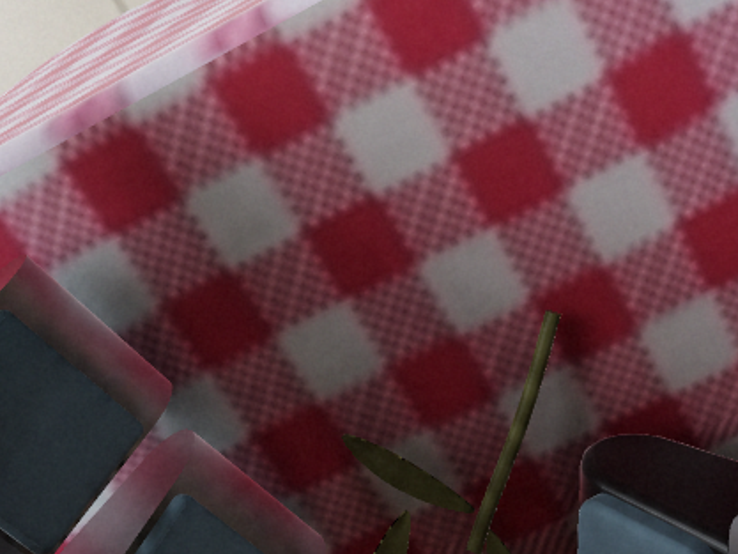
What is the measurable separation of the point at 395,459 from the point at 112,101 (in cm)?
5.8

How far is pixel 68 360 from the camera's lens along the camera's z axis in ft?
0.379

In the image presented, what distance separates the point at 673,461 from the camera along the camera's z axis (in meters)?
0.121

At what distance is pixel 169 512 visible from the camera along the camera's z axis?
118 millimetres

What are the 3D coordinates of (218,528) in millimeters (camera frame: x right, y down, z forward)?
(-18, 30, 120)

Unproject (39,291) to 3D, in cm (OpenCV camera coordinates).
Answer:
(-3.8, 0.2, 11.5)

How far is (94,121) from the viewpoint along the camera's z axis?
0.394 ft

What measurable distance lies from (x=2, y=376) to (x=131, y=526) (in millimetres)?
25

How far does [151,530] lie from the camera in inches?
4.65

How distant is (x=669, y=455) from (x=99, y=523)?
0.073m

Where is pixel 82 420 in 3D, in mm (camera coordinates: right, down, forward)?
(-32, 16, 113)

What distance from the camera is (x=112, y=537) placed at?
122mm

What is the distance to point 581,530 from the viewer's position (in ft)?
0.388

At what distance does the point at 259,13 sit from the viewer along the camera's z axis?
0.115 metres

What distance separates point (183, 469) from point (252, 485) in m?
0.011

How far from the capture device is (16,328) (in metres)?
0.110
